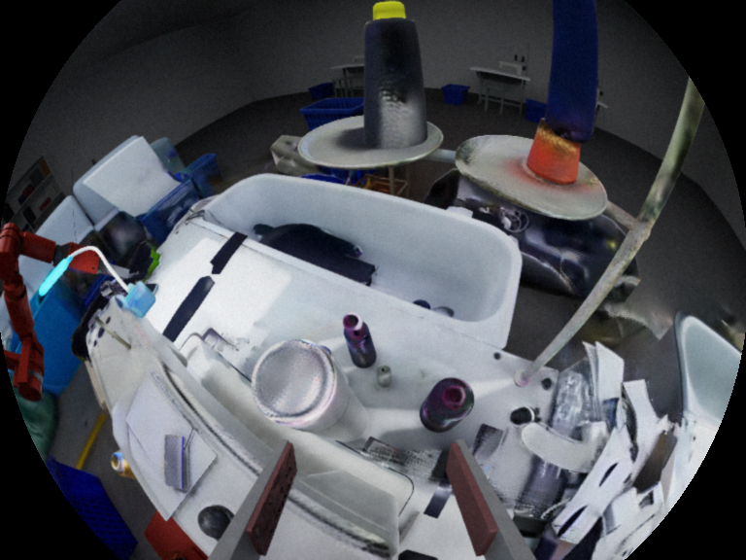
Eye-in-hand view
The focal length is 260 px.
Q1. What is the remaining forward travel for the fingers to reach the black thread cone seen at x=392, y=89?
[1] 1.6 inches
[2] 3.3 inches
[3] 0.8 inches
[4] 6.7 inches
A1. 1

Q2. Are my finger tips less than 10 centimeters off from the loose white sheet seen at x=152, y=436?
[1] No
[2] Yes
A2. 1

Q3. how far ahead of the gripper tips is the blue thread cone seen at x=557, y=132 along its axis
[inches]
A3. 0.5 inches.

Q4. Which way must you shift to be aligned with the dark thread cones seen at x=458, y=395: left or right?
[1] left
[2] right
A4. 2

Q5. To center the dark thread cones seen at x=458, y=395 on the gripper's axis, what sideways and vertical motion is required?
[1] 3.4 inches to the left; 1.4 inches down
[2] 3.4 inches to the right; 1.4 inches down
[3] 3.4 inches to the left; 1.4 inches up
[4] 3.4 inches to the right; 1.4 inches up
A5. 2

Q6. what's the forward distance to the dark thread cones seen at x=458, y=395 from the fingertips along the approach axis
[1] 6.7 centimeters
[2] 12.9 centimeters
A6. 2

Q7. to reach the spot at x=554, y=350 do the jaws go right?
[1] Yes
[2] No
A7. 1

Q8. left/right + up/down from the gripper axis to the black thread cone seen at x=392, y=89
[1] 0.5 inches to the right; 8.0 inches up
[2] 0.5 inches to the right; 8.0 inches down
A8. 1

